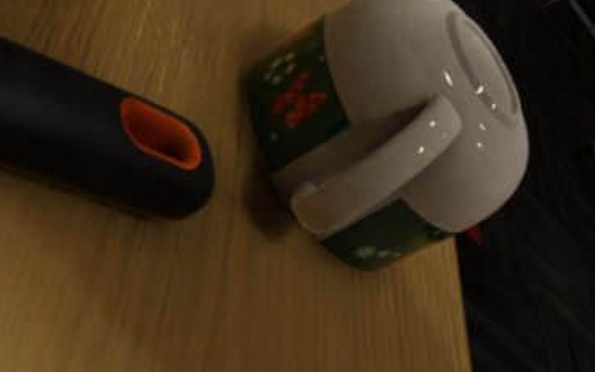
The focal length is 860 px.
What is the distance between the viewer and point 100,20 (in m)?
0.321

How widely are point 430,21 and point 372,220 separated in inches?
3.33

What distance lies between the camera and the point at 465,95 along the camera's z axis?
1.131 ft

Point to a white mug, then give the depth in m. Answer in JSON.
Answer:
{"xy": [408, 143], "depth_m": 0.314}

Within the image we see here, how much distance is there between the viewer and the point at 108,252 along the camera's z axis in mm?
267

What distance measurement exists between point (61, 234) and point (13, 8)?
0.272ft

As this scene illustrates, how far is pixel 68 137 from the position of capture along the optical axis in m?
0.241

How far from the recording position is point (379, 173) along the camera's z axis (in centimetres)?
31.2

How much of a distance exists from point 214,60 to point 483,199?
0.130 metres

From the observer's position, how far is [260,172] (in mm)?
363

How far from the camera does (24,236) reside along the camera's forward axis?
0.243 metres

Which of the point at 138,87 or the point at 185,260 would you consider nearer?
the point at 185,260

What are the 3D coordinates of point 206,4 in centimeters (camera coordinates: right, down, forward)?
(-4.2, -8.3, 39.3)

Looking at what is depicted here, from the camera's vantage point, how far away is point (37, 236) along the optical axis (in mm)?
247

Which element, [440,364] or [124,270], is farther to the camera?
[440,364]

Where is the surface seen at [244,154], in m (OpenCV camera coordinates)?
(-0.022, -0.013, 0.359)

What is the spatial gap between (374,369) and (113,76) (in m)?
0.163

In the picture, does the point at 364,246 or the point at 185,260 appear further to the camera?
the point at 364,246
